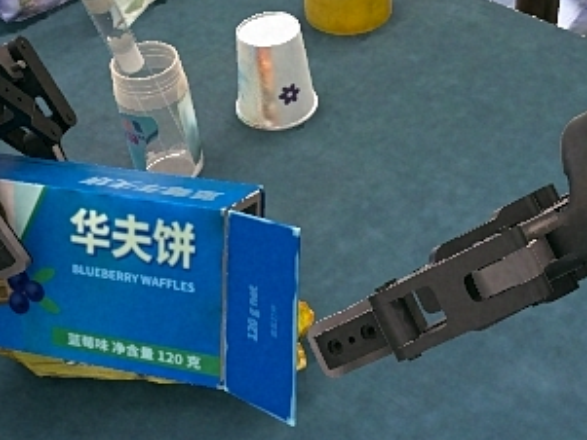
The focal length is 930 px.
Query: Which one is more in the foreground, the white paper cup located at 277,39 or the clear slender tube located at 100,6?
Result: The clear slender tube.
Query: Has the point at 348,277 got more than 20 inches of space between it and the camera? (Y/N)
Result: Y.
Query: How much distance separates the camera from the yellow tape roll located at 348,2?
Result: 35.7 inches.
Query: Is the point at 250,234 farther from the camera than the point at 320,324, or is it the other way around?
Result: The point at 250,234.
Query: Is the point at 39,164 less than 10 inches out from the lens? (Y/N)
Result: N.
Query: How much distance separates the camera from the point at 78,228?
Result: 19.3 inches.
